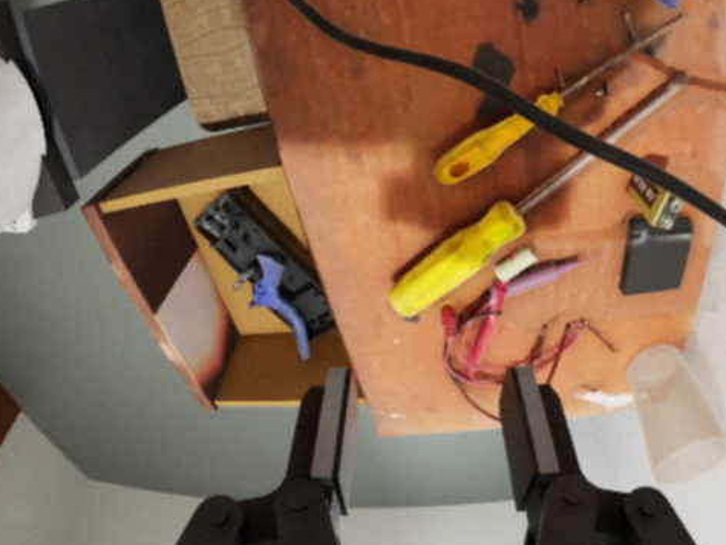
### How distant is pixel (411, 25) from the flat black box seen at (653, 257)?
I'd say 22.6 cm.

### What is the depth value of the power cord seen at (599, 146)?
Estimated at 11.2 cm.

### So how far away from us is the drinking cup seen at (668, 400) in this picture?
I'd say 30.3 cm.

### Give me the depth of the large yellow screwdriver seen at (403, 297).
31.0 cm.

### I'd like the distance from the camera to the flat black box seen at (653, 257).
28.4 cm, roughly.

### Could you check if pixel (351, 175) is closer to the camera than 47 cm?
yes

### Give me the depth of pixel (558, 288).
I'd say 32.6 cm.

